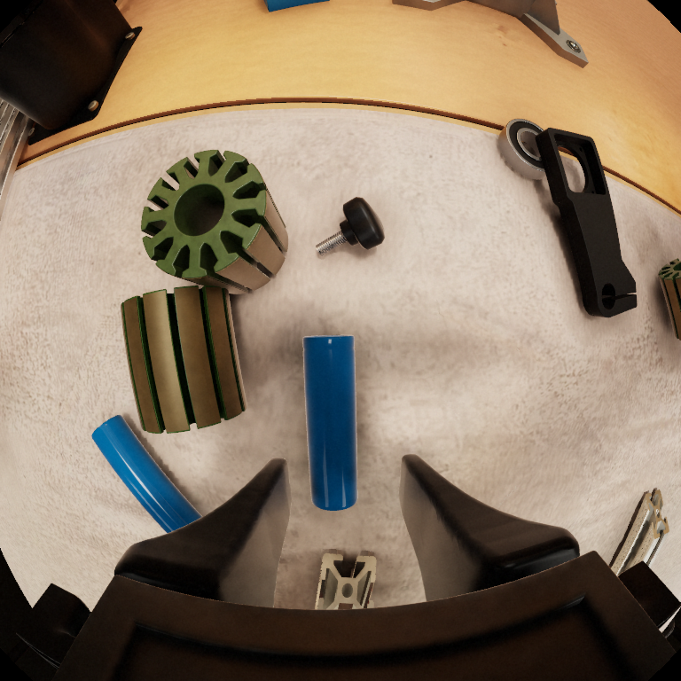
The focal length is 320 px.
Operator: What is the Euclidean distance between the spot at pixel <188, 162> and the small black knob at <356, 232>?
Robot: 0.060 m
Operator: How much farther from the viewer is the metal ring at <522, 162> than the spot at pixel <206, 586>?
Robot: 0.076 m
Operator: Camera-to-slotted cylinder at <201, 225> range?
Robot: 0.097 m
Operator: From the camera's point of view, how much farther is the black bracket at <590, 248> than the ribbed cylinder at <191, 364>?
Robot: 0.022 m
